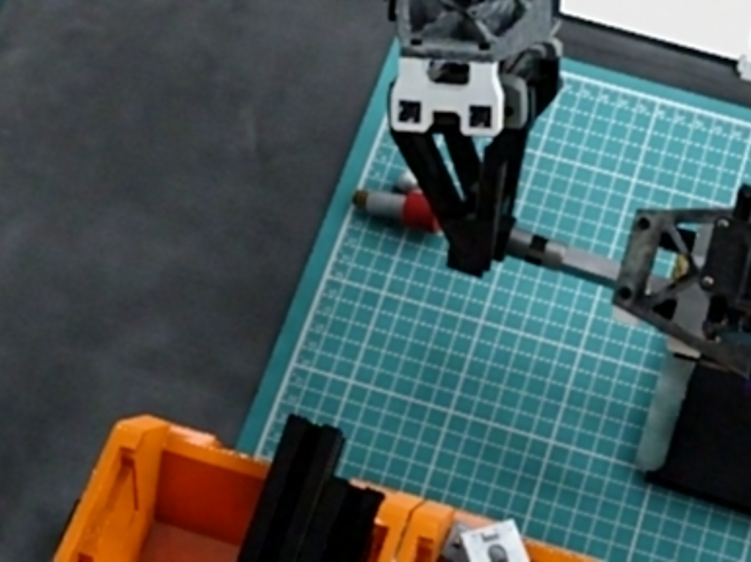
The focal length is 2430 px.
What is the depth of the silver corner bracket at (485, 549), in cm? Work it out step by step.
Physical size ≈ 2.1 cm
Edges: (463, 555), (521, 540)
Apparent size = √((521 − 463)² + (555 − 540)²) = 60 px
Depth = focal length × physical size / apparent size = 2430 × 2.1 / 60 = 85.0 cm
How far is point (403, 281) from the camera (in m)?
1.194
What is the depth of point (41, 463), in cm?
114.4
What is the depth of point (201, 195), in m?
1.221
